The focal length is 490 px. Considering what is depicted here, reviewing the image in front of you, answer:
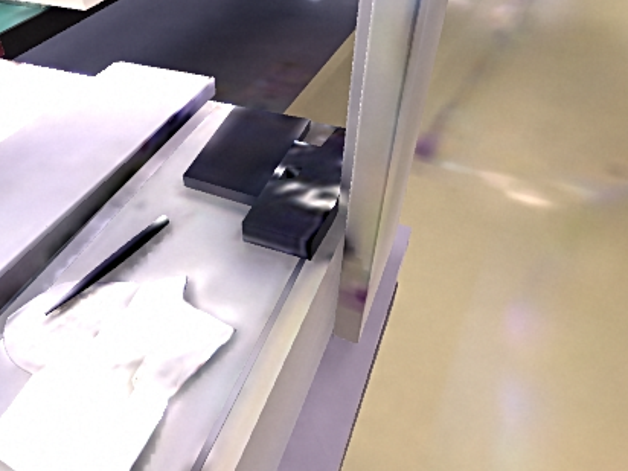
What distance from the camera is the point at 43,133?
0.354 meters

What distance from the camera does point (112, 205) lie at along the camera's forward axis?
0.329 m

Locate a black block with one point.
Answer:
[308,195]

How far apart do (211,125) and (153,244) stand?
5.56 inches

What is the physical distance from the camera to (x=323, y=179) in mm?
332

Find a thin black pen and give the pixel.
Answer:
(119, 258)

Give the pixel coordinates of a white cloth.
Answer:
(112, 368)

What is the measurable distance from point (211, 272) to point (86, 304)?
0.247 feet

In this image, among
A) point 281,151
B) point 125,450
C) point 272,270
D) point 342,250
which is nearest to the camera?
point 125,450

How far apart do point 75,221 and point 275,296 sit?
14.2 cm

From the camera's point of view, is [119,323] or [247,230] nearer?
[119,323]

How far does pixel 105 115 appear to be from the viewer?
1.237ft

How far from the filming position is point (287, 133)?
38.0 cm

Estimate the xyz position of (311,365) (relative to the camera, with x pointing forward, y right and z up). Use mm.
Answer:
(348, -5, -86)

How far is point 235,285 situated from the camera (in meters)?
0.288

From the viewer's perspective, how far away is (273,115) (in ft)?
1.307

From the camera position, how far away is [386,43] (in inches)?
9.05

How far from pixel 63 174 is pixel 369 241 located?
0.697 feet

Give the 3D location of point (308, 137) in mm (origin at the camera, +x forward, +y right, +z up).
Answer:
(396, -6, 79)

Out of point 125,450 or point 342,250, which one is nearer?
point 125,450
